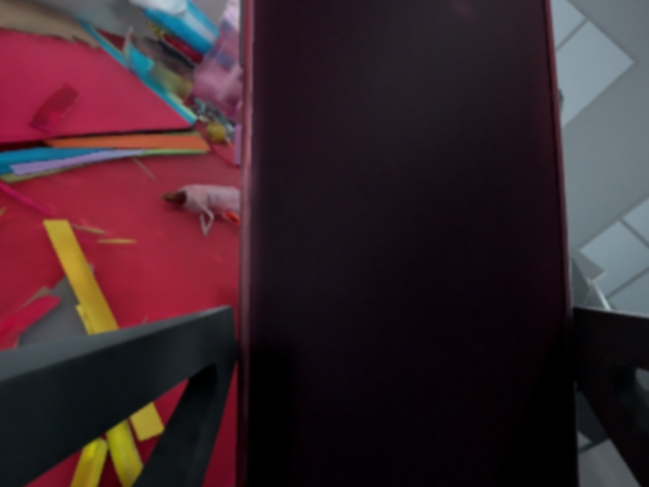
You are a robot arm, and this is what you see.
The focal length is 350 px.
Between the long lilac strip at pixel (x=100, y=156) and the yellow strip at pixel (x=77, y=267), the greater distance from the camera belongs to the long lilac strip.
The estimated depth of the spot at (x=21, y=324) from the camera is 7.0 in.
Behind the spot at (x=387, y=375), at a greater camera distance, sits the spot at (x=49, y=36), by 11.8 in.
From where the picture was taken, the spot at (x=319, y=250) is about 3.4 in away.
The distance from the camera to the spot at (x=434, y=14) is 3.4 in.
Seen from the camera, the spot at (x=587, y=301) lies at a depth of 16.6 in.
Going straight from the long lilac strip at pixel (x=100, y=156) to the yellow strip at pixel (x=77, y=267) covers 5.4 in.
